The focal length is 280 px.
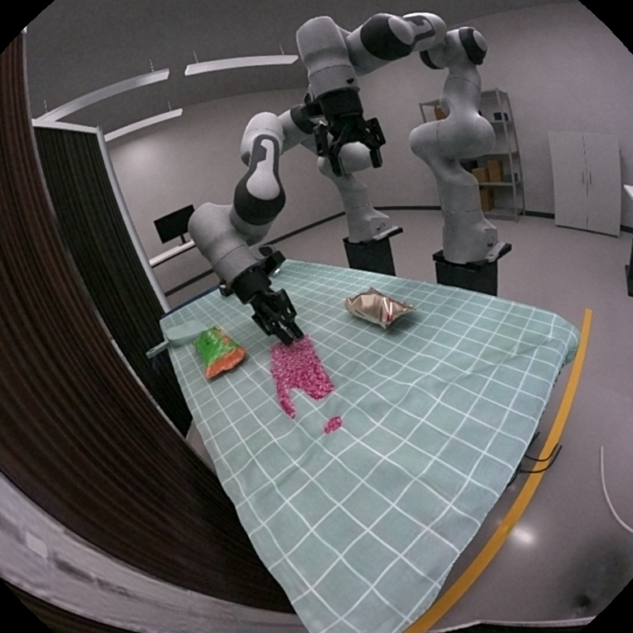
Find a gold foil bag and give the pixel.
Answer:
(359, 305)

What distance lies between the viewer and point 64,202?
0.741 m

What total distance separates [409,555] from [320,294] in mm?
668

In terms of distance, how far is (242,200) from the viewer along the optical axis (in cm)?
47.3

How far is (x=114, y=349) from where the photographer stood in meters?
0.503

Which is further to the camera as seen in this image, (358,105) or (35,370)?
(358,105)

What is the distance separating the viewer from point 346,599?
174 mm

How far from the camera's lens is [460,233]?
2.161 feet

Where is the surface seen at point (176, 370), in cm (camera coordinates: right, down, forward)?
(-35.0, 13.5, 64.1)

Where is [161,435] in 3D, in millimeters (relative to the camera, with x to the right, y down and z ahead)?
(-351, 270, 537)

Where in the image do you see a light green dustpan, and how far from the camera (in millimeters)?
(181,332), 784 millimeters

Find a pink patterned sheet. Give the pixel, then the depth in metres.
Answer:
[302, 376], 0.491 metres

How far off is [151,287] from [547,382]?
159.4cm

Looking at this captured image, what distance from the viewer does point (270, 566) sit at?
225 mm

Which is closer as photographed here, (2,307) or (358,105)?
(2,307)

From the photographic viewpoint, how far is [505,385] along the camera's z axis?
0.339 m

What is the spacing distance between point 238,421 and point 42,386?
31.3 cm

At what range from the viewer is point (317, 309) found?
0.716 meters

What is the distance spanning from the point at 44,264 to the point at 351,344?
1.931ft

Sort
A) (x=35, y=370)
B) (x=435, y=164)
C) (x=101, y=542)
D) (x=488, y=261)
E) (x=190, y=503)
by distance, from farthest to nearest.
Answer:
(x=488, y=261) > (x=435, y=164) > (x=190, y=503) > (x=35, y=370) > (x=101, y=542)
